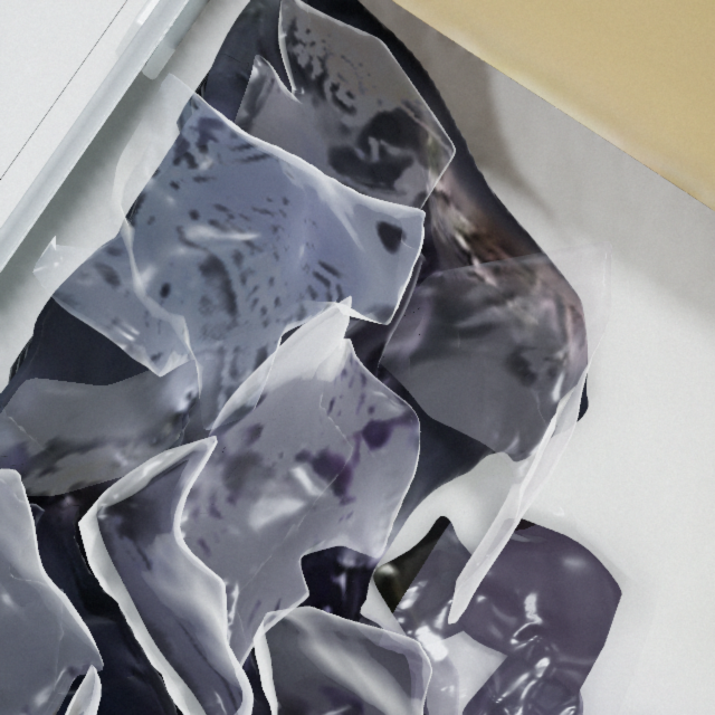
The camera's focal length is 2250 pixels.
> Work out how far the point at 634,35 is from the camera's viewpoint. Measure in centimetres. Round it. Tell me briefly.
About 88cm from the camera.
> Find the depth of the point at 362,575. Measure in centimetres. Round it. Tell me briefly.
Roughly 103cm from the viewpoint.
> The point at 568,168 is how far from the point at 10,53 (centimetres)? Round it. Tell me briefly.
Approximately 28cm.
